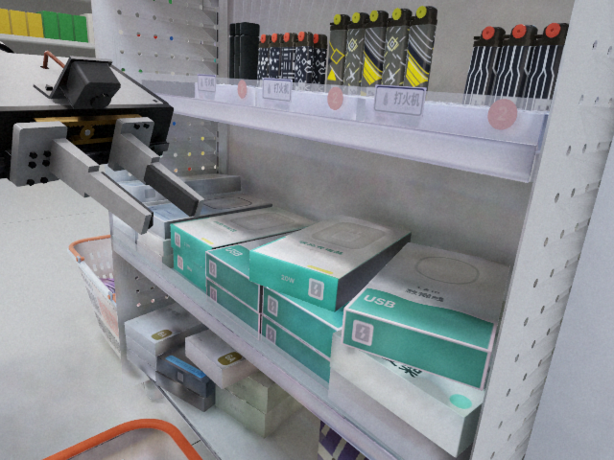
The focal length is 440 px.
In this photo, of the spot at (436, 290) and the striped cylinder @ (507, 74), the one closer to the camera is the striped cylinder @ (507, 74).
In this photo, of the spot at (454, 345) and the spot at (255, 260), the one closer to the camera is the spot at (454, 345).
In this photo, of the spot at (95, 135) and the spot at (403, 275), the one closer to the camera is the spot at (95, 135).
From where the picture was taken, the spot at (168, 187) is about 11.0 inches away.
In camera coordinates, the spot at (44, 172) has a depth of 10.5 inches.
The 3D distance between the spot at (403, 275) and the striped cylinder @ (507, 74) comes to 6.8 inches.
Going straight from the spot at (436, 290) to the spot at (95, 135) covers 10.8 inches.
